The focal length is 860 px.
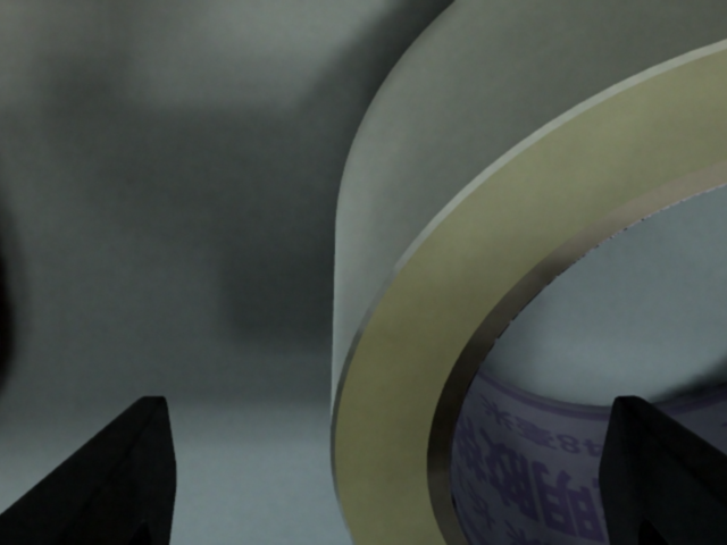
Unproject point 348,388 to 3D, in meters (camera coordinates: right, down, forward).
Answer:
(-0.002, 0.013, 0.096)

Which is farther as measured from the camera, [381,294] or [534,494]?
[534,494]

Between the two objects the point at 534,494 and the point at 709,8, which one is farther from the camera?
the point at 534,494

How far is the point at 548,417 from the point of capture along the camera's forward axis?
15.9 cm

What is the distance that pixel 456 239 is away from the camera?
0.09 meters

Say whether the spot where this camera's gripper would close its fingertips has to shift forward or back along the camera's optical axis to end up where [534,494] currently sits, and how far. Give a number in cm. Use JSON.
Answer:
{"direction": "forward", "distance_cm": 3.1}

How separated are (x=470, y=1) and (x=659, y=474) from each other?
67mm

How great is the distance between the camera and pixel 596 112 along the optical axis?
78 millimetres

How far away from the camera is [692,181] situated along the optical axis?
0.270 ft

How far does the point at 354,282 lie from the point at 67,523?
0.04 meters

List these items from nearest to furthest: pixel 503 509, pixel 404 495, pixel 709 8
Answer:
pixel 709 8
pixel 404 495
pixel 503 509

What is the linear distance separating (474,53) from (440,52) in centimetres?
1.0

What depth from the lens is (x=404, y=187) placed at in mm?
97

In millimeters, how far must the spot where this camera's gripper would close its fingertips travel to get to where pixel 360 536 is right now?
14

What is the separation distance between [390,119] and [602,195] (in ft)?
0.13

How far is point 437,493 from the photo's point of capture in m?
0.10

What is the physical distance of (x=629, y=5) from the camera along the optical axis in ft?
0.29

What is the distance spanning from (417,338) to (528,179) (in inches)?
0.84

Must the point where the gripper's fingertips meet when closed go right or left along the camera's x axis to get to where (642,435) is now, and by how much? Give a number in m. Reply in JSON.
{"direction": "right", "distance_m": 0.027}

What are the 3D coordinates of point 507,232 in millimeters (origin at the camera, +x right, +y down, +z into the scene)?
(14, -4, 85)

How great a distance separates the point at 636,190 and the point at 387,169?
0.03 meters

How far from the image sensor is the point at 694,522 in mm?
81

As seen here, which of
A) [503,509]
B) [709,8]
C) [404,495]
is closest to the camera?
[709,8]

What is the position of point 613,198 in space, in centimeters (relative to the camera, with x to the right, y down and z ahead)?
(2.4, -0.7, 8.3)

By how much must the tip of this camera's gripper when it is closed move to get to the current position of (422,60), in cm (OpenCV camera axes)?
(0.5, -4.9, 1.0)

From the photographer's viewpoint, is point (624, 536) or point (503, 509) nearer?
point (624, 536)

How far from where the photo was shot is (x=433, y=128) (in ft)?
0.33
